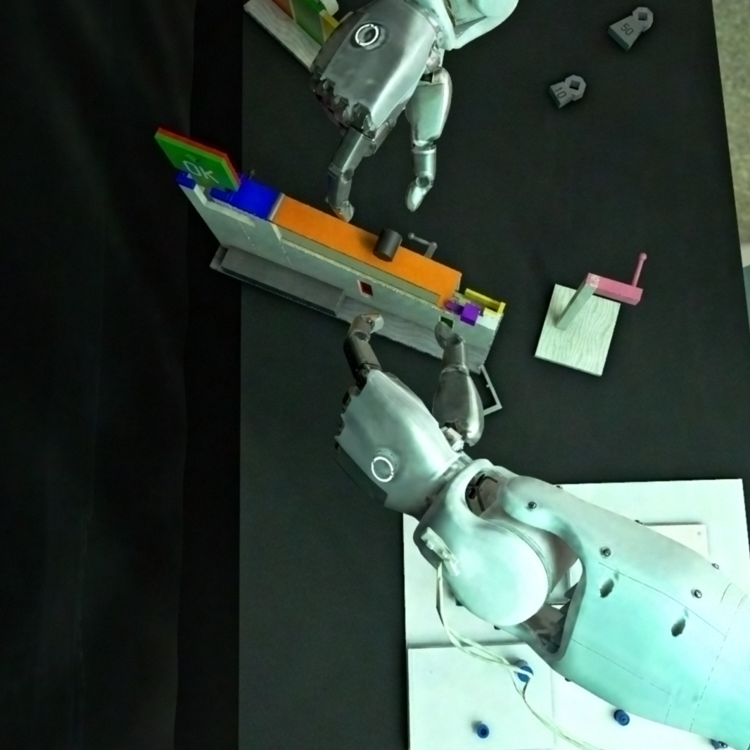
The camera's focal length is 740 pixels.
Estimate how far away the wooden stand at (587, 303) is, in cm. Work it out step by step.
Physical size ≈ 8.1 cm
Endpoints: (552, 293), (618, 313)
Size in pixels = √((618 − 552)² + (313 − 293)²) = 69 px
Distance from the camera = focal length × physical size ÷ size in pixels = 740 × 8.1 ÷ 69 = 86.9 cm
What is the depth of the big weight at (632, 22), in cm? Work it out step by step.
Physical size ≈ 5.7 cm
Endpoints: (616, 40), (647, 8)
Size in pixels = √((647 − 616)² + (40 − 8)²) = 45 px
Distance from the camera = focal length × physical size ÷ size in pixels = 740 × 5.7 ÷ 45 = 93.7 cm
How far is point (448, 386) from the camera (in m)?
0.60
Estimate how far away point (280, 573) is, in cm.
81.1
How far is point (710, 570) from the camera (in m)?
0.48
